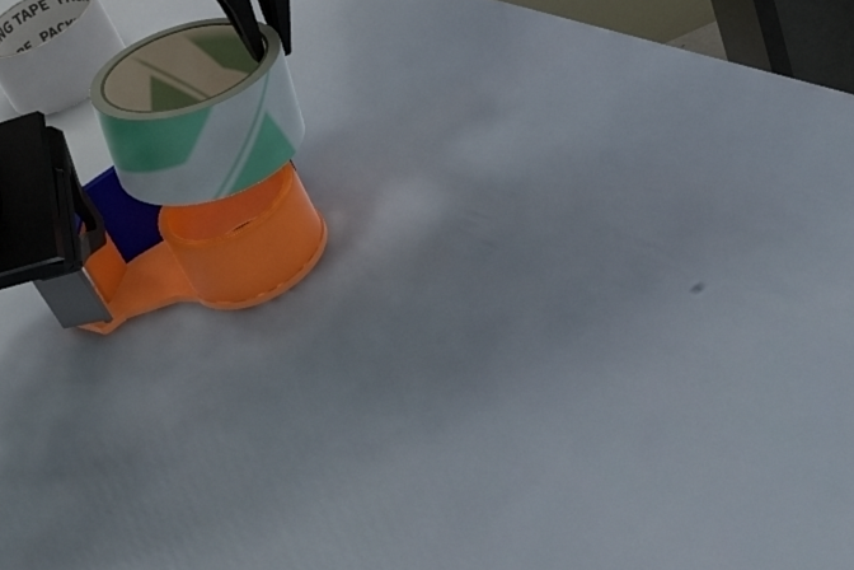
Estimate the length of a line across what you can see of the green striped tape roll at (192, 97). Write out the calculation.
Physical size: about 8.9 cm
Opposite edges: (105, 143), (292, 81)
Size in pixels = sqrt((292 - 105)^2 + (143 - 81)^2) = 197 px
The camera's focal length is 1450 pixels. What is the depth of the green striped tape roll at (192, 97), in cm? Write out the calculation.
Depth = focal length * physical size / size in pixels = 1450 * 8.9 / 197 = 65.5 cm
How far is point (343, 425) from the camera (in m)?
0.594
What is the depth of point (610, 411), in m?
0.544
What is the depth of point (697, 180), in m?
0.627
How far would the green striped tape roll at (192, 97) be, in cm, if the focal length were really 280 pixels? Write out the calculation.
Depth = focal length * physical size / size in pixels = 280 * 8.9 / 197 = 12.6 cm
